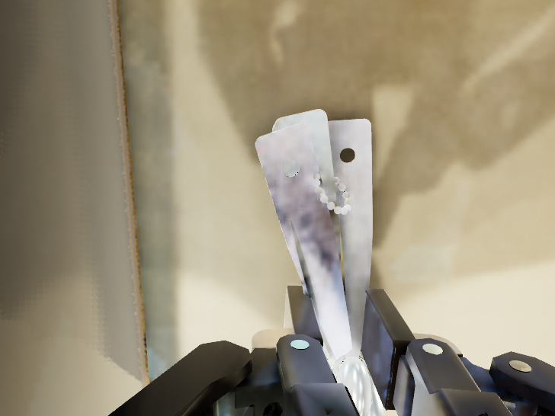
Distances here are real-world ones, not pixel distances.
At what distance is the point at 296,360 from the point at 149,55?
108 mm

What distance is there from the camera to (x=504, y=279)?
0.655 ft

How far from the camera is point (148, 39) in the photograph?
0.154m

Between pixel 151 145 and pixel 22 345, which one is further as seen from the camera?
pixel 151 145

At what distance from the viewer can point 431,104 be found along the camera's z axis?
168 millimetres

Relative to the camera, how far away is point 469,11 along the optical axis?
15.6 centimetres

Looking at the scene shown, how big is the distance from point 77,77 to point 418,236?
135 millimetres

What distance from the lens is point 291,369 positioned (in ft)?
0.356

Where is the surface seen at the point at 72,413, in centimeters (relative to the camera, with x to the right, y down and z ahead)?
(-5.4, 5.4, 12.1)

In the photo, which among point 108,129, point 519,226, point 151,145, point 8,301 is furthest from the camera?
point 519,226

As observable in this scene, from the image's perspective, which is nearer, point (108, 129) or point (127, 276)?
point (108, 129)

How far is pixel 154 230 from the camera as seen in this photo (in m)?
0.183

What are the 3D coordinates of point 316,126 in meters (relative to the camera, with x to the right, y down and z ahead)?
(0.011, -0.022, 0.133)

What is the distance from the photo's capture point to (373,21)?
0.156m

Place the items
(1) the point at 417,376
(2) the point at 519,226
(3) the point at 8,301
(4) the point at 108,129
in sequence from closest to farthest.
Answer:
(3) the point at 8,301
(1) the point at 417,376
(4) the point at 108,129
(2) the point at 519,226

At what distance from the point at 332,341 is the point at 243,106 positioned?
0.086 metres

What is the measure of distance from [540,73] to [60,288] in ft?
0.533

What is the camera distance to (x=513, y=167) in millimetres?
179

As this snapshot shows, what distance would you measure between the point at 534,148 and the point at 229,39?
11.4cm

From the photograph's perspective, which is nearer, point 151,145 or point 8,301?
point 8,301

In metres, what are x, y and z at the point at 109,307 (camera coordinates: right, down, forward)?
(-0.056, 0.033, 0.153)

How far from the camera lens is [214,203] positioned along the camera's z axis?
17.9 centimetres

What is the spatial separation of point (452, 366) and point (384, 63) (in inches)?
3.81
